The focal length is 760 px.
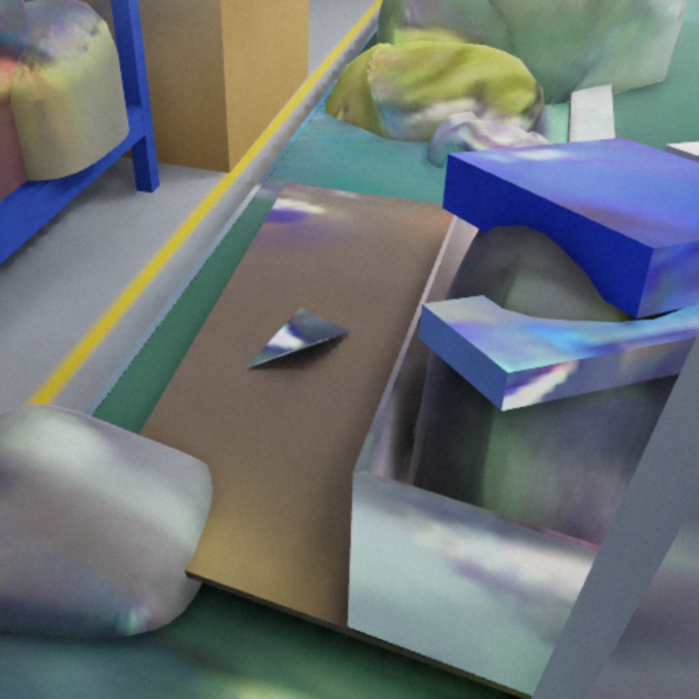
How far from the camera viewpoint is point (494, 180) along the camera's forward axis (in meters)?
0.35

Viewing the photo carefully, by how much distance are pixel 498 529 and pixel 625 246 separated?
11.6 cm

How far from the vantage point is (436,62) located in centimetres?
78.4

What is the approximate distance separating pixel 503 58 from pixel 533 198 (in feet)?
1.77

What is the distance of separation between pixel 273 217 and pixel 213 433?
24.6 centimetres

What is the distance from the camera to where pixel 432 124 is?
0.79 m

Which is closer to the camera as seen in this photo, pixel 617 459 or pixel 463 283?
pixel 617 459

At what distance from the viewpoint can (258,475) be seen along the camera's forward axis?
1.318ft

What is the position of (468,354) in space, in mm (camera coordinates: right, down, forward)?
(43, 2, 273)

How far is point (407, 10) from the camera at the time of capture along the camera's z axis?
87.6cm

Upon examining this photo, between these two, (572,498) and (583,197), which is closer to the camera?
(572,498)

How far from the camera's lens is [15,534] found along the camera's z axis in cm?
34.7

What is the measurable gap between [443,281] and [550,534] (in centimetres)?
21.7

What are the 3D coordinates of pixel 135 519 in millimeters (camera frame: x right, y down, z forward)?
(-99, 79, 353)

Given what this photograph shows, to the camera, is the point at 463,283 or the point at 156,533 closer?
the point at 463,283

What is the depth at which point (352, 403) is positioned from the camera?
44.8 centimetres

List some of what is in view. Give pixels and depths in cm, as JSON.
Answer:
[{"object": "light blue slab", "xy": [520, 354], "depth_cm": 26.5}, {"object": "flat blue block", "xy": [628, 198], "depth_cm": 32.3}]

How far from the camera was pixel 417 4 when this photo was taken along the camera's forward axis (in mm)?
868
